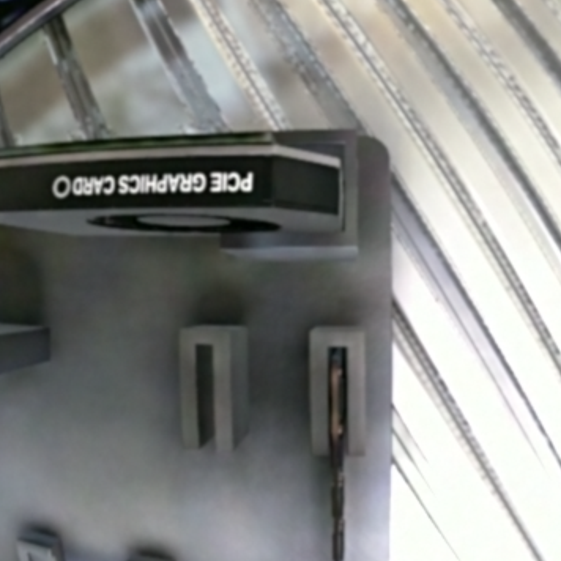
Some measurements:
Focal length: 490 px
Question: Compare the depth of pixel (145, 263) and the graphics card at (111, 188). Which is farther?
Answer: Pixel (145, 263)

Question: How much distance separates the camera from pixel (103, 471)? Don't use digits.
Answer: One hundred fifty-eight millimetres

Question: depth of pixel (41, 128) relative to pixel (500, 189), how much more
Don't use digits.
Answer: Twenty-seven millimetres

